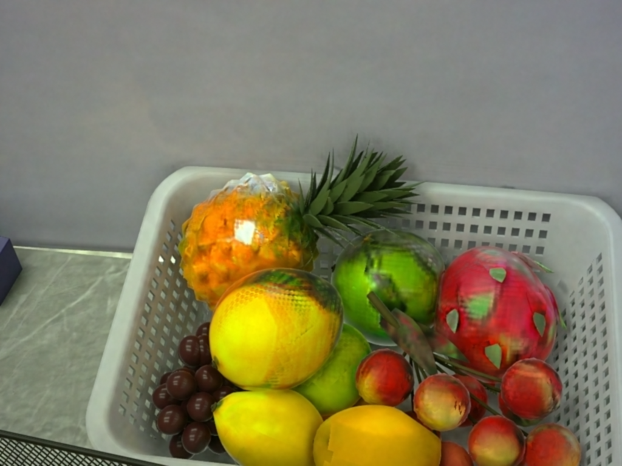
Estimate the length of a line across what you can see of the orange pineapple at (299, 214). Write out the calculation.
Actual size ≈ 17.3 cm
Opposite edges: (181, 261), (403, 173)
Size in pixels = √((403 - 181)² + (261 - 173)²) = 239 px
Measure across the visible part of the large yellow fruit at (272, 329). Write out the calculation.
Actual size ≈ 9.0 cm
Opposite edges: (209, 329), (342, 329)
Size in pixels = 342 - 209 = 133 px
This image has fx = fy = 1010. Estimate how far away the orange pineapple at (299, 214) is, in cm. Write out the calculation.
Distance from the camera = focal length · actual size / size in pixels = 1010 · 17.3 / 239 = 73.1 cm
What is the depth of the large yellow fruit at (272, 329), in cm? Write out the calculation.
Distance from the camera = focal length · actual size / size in pixels = 1010 · 9.0 / 133 = 68.3 cm
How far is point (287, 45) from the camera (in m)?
0.673
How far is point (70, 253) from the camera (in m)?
0.867
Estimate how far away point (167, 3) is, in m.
0.659
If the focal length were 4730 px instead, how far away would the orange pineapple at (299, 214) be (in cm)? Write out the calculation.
Distance from the camera = focal length · actual size / size in pixels = 4730 · 17.3 / 239 = 342.4 cm
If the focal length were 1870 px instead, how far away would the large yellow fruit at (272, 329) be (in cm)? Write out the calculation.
Distance from the camera = focal length · actual size / size in pixels = 1870 · 9.0 / 133 = 126.5 cm
